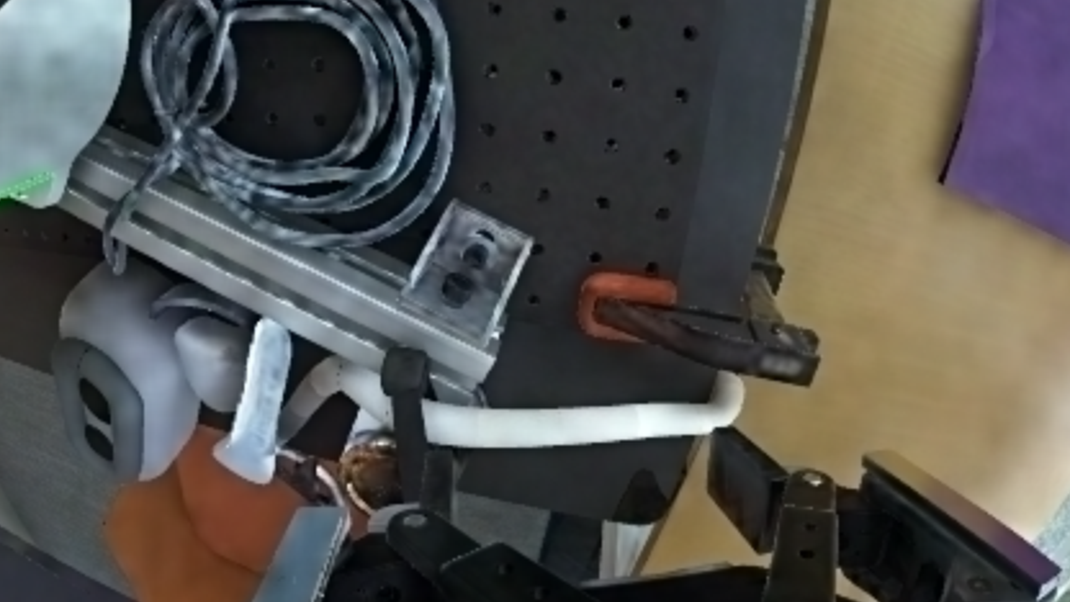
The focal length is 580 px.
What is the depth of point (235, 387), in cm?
29.2
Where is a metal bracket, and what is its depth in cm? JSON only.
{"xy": [466, 255], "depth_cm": 24.3}
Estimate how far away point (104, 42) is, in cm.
17.8
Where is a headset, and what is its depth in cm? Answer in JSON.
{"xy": [135, 348], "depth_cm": 27.4}
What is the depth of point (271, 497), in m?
1.063
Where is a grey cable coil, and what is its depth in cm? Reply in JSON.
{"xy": [204, 165], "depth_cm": 23.2}
